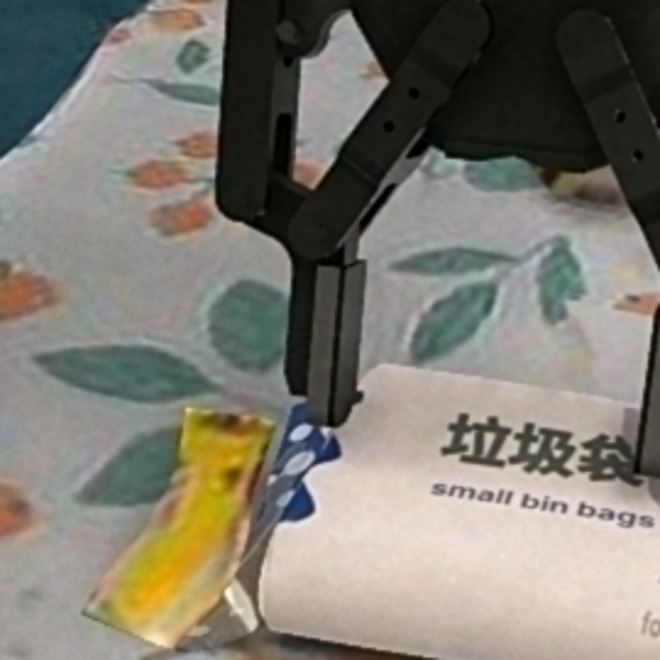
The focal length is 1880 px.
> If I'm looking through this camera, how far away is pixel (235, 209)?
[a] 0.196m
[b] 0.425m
[b]
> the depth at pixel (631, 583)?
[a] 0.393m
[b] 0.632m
[a]
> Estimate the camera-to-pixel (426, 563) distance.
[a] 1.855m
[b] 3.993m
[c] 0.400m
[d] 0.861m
[c]
